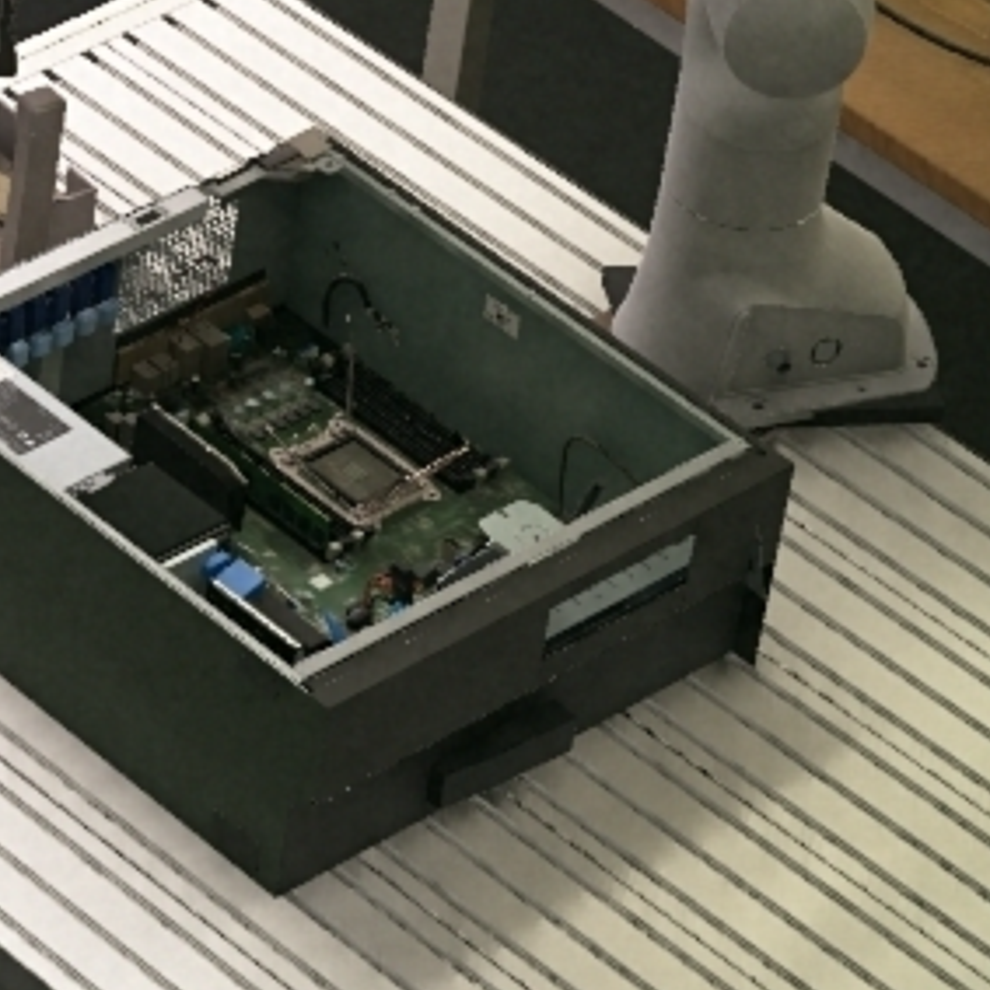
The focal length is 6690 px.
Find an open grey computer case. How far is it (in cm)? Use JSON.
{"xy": [166, 655], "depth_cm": 422.5}
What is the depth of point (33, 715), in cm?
435.7
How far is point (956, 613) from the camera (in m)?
4.493
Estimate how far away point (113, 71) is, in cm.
492.6
